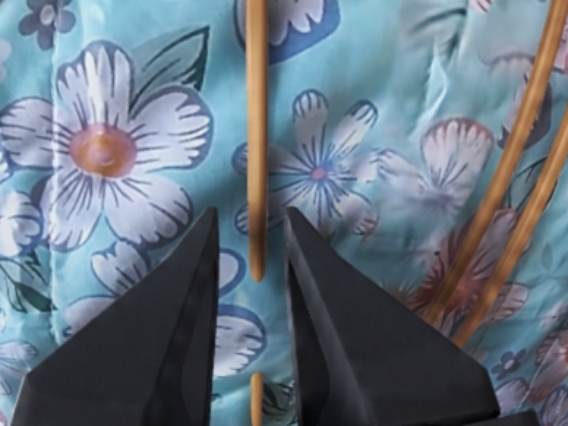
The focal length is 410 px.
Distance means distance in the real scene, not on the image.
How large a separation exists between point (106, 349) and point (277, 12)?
0.311ft

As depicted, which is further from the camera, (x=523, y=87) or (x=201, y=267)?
(x=523, y=87)

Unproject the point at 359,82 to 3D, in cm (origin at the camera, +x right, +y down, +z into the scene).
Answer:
(2.3, -3.9, 11.7)

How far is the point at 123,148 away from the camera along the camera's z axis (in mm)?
117

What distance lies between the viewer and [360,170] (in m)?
0.128

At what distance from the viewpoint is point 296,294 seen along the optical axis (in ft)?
0.345

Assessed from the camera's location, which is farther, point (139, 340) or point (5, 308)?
point (5, 308)

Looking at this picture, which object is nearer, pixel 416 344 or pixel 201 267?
pixel 416 344

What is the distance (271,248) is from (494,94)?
92mm

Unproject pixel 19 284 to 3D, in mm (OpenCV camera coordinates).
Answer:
(-93, 26, 123)

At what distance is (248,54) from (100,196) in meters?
0.063

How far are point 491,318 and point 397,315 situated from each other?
0.126m

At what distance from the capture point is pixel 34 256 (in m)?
0.122

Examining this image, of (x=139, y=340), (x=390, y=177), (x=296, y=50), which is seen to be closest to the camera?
(x=139, y=340)

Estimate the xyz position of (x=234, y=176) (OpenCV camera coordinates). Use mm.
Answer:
(-14, -11, 120)

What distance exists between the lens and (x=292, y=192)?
0.418 feet

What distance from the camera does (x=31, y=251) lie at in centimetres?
12.1

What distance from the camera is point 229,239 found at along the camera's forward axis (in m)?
0.129

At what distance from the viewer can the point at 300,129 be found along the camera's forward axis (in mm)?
118

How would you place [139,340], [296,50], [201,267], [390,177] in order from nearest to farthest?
[139,340] < [201,267] < [296,50] < [390,177]

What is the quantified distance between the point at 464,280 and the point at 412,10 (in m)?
0.099

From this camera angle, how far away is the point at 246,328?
13.5cm
